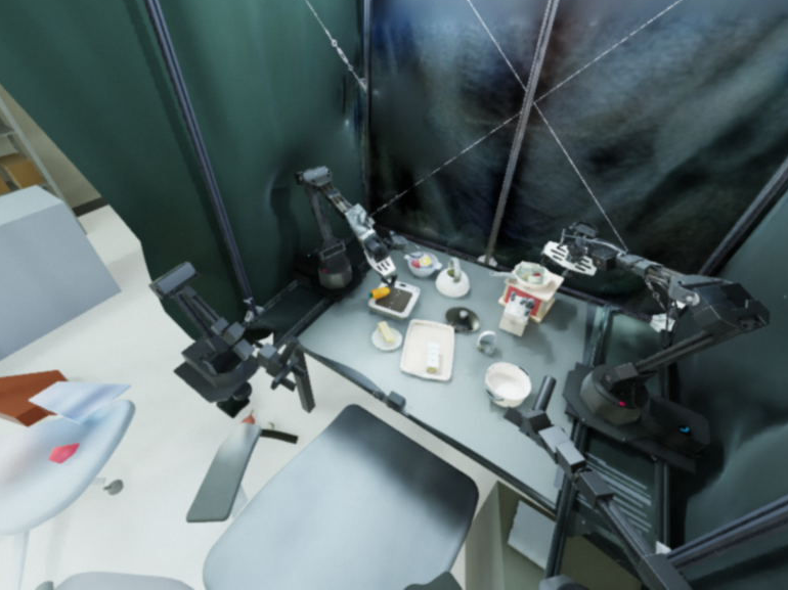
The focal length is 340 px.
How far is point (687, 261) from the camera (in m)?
1.016
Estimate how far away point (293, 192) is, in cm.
132.3
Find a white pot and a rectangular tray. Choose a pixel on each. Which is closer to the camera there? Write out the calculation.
White pot: pixel (504, 375), depth ~ 100.4 cm
Rectangular tray: pixel (418, 343), depth ~ 111.6 cm
Depths: 100.4 < 111.6
Closer: white pot
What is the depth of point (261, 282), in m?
1.215
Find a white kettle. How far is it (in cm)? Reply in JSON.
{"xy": [451, 282], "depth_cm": 125.9}
